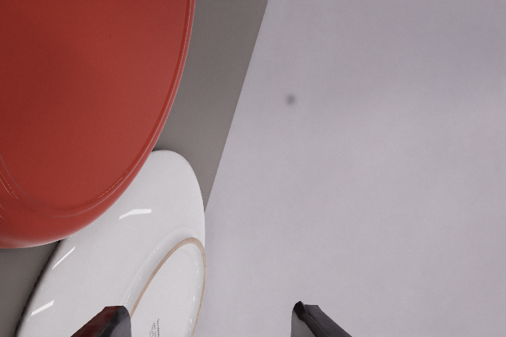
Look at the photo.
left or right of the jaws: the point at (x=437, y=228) It's right for the point at (x=437, y=228).
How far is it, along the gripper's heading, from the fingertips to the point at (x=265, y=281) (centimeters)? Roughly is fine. The point at (x=265, y=281): 19 centimeters.
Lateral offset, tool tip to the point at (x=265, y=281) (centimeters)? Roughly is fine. 4 centimeters to the right to line up with the point at (x=265, y=281).
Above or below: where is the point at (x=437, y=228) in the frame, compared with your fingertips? In the frame, the point at (x=437, y=228) is above the fingertips.
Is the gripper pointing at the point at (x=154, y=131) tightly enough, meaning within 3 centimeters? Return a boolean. False
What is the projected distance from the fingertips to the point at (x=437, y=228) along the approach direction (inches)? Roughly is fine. Close to 8 inches.
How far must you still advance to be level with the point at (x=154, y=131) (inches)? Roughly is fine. 5 inches ahead.
